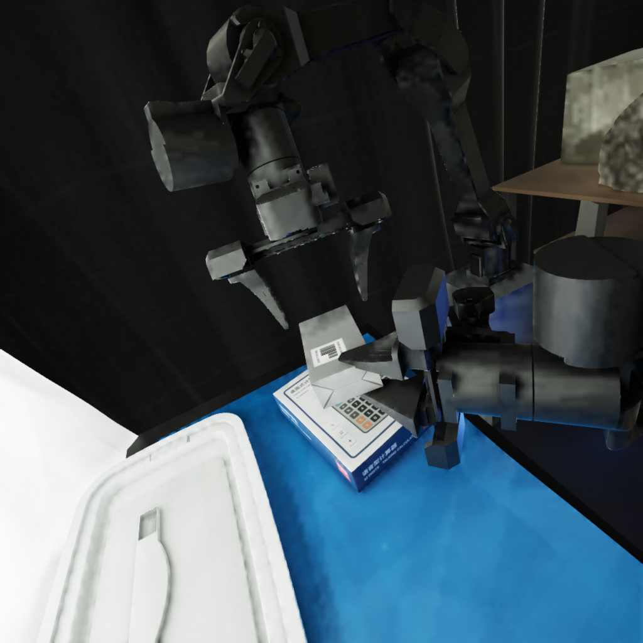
Estimate depth: the small box at x=319, y=348. Tell me briefly.
=> Maybe 35.1cm.
What's the camera depth reading for the point at x=307, y=43? Tell me briefly.
=> Close to 31.6cm.
What depth would a depth sensor at the camera report for the point at x=94, y=508? Answer in a sentence.
=> The point at x=94, y=508 sits about 43.0cm away.
